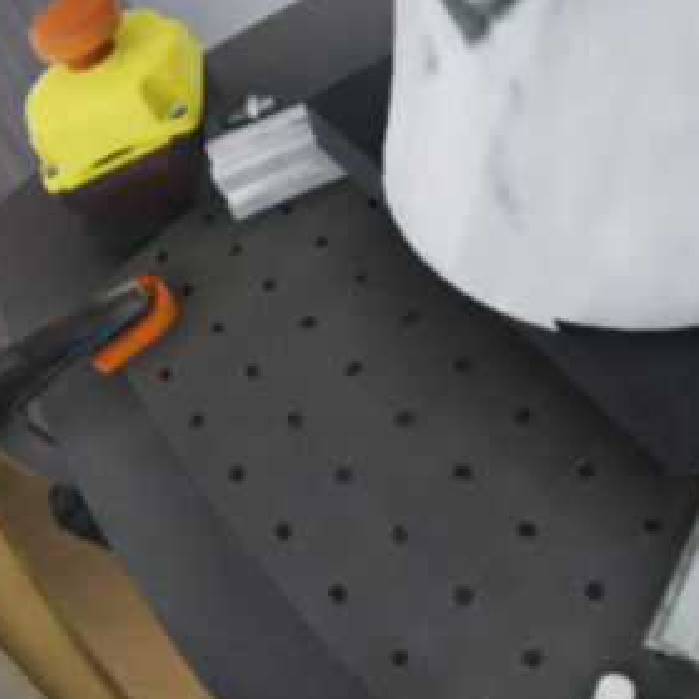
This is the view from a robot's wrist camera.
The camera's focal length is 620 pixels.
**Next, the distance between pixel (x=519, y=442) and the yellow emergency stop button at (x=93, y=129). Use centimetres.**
The distance is about 19.8 cm.

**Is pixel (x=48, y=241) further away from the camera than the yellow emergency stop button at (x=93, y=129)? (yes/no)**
Yes.

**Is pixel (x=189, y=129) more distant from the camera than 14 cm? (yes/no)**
Yes.

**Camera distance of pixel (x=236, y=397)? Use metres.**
0.211 m.

